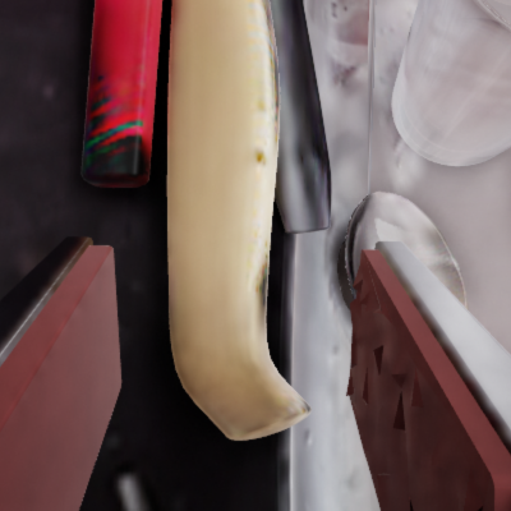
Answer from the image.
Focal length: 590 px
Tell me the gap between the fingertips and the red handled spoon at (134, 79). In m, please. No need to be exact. Close to 0.05 m.
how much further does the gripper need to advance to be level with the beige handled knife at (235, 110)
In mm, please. Still 24 mm.
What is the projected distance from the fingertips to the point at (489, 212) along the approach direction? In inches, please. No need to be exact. 6 in or so.
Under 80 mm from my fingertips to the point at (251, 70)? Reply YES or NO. YES
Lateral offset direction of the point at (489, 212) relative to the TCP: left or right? Right for the point at (489, 212).
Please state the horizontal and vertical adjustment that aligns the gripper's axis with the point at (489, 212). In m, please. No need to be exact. It's 0.10 m right and 0.03 m down.
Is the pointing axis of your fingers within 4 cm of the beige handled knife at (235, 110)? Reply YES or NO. YES
